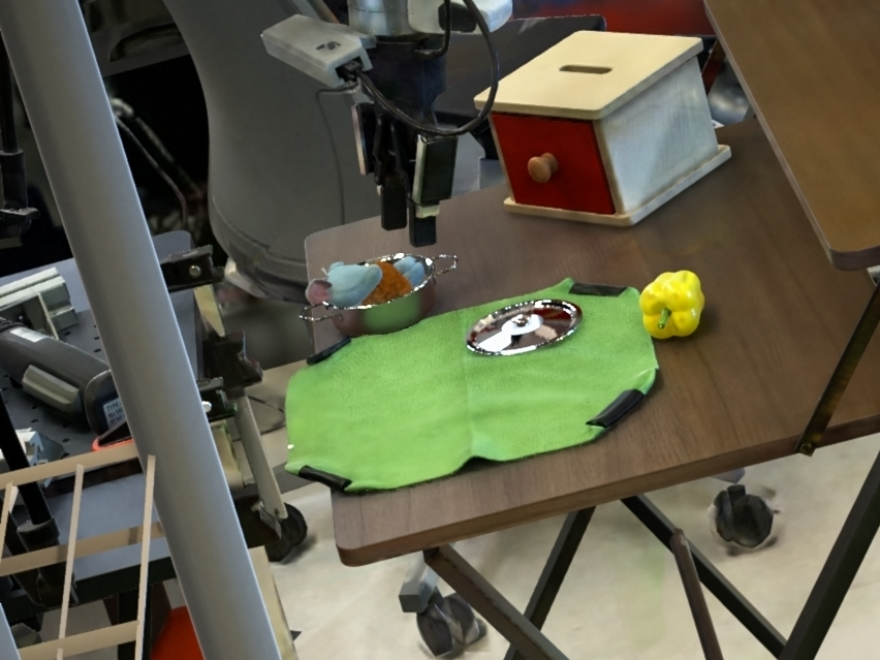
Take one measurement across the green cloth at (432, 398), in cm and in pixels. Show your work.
Physical size ≈ 29.7 cm
Opposite edges: (287, 436), (651, 341)
Size in pixels = sqrt((651 - 287)^2 + (436 - 341)^2) = 376 px
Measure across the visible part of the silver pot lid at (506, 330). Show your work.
Physical size ≈ 9.8 cm
Opposite edges: (464, 341), (582, 312)
Size in pixels = sqrt((582 - 464)^2 + (341 - 312)^2) = 122 px
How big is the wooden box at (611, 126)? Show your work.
Physical size ≈ 18.9 cm
Opposite edges: (496, 149), (709, 108)
Size in pixels = sqrt((709 - 496)^2 + (149 - 108)^2) = 217 px
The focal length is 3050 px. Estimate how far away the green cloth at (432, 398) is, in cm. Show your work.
Depth = focal length * physical size / size in pixels = 3050 * 29.7 / 376 = 240.9 cm
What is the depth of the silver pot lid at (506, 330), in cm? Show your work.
Depth = focal length * physical size / size in pixels = 3050 * 9.8 / 122 = 245.0 cm
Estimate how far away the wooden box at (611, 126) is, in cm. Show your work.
Depth = focal length * physical size / size in pixels = 3050 * 18.9 / 217 = 265.6 cm
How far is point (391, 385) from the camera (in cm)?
244.3
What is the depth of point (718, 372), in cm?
233.3
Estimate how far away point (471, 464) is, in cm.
229.4
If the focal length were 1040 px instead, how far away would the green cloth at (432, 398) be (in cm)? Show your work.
Depth = focal length * physical size / size in pixels = 1040 * 29.7 / 376 = 82.1 cm
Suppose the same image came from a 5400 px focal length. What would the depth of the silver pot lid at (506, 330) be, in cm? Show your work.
Depth = focal length * physical size / size in pixels = 5400 * 9.8 / 122 = 433.8 cm
